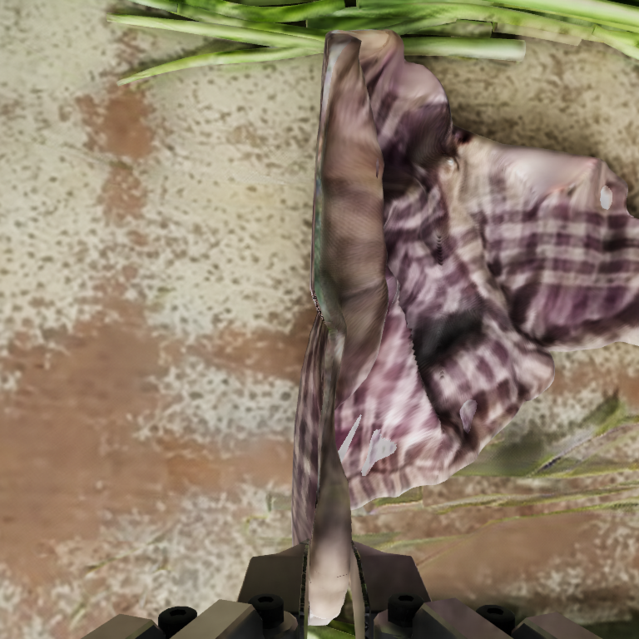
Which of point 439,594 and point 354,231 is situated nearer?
point 354,231

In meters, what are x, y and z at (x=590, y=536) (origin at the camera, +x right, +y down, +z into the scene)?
(0.130, 0.104, 0.284)

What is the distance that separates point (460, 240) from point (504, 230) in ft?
0.076

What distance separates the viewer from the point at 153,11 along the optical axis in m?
0.251

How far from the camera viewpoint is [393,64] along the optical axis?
220 mm

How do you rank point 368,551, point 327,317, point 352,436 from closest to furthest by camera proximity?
point 368,551
point 327,317
point 352,436

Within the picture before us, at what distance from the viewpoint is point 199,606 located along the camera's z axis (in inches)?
10.04

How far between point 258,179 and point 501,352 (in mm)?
128

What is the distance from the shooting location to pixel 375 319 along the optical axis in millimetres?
199

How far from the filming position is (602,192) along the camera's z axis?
278mm

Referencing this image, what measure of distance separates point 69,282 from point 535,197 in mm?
202

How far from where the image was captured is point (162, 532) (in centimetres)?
25.2

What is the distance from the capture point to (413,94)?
23.4cm

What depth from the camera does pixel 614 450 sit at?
28.6 centimetres

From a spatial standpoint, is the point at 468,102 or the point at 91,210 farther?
the point at 468,102

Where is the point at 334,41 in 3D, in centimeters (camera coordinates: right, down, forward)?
(0.5, -8.7, 18.5)

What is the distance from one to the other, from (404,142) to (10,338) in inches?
7.13

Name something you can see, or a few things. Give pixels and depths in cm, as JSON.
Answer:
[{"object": "purple plaid cloth", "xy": [397, 259], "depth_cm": 24.4}, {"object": "trimmed stalk", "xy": [156, 22], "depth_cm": 24.7}]
